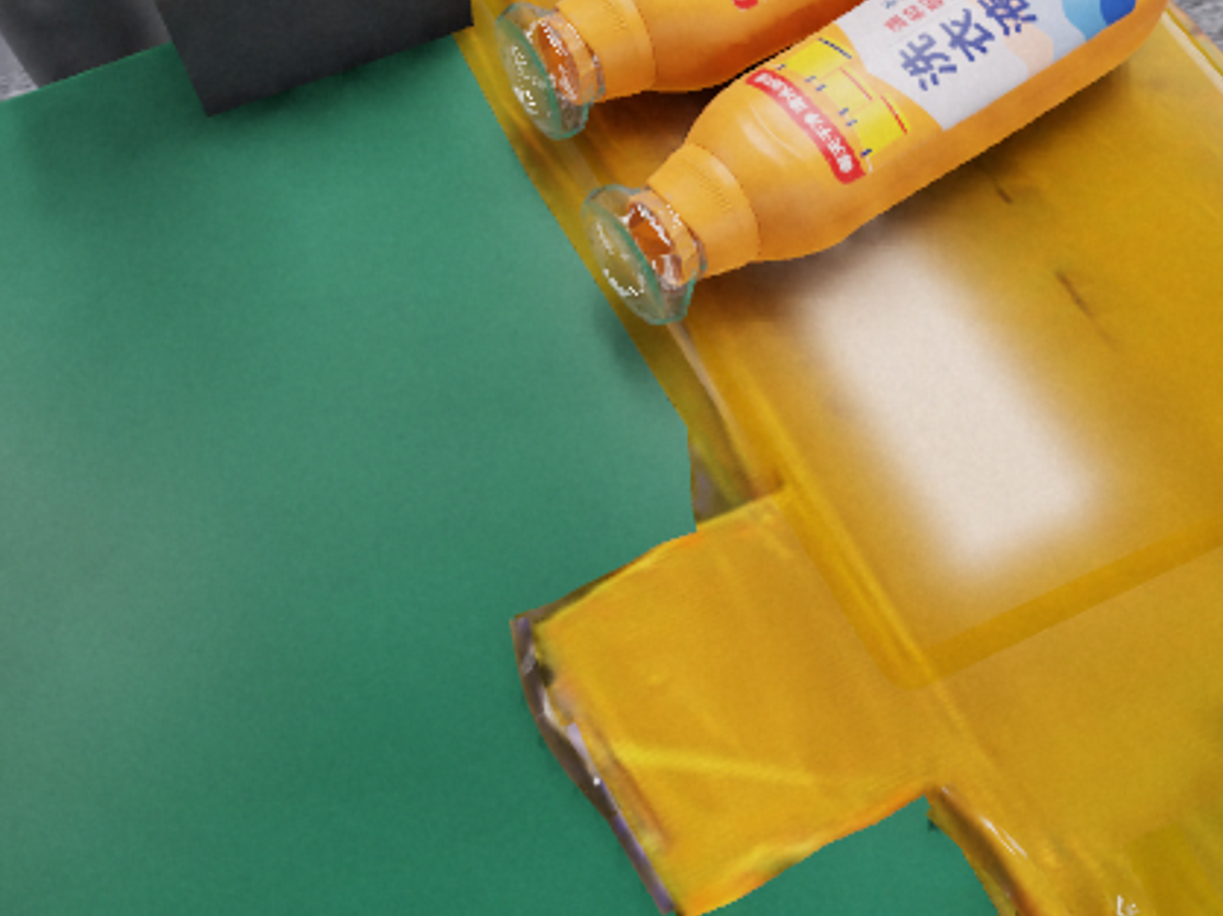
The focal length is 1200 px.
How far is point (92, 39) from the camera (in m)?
0.75
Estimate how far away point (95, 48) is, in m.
0.75
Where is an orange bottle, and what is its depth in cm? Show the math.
Position in the image: (765, 168)
Opposite edges: (868, 0), (968, 158)
Size in the image = √((968 − 868)² + (158 − 0)²) = 187 px
Actual size ≈ 8.2 cm
Depth = focal length × actual size / size in the image = 1200 × 8.2 / 187 = 52.6 cm
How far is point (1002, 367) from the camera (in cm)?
51.9
